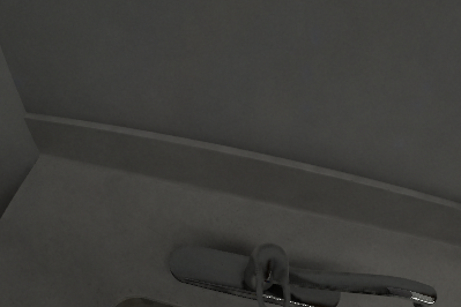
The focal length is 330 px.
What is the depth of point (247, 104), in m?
0.412
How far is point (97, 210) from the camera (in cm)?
52.9
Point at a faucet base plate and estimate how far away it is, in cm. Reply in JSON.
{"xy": [208, 271], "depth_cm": 45.3}
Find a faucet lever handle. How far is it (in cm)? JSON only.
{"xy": [269, 262], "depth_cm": 36.9}
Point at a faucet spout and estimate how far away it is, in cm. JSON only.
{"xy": [354, 285], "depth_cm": 34.4}
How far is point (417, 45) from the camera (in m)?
0.277
